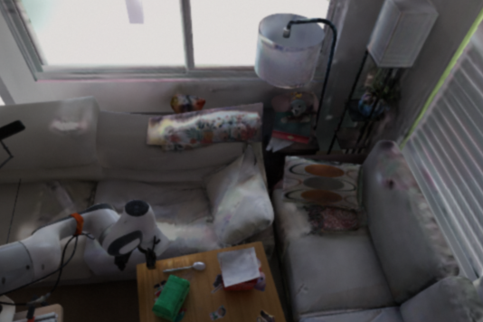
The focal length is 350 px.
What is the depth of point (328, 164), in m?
2.144
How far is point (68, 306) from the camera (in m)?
2.143
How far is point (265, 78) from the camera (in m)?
1.964
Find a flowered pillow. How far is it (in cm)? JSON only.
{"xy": [230, 119], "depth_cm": 214.3}
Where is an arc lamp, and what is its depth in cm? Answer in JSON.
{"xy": [291, 33], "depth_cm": 206.2}
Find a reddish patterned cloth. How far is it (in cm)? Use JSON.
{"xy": [345, 222], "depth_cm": 210.3}
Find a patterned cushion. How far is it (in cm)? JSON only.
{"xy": [323, 181], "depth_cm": 209.6}
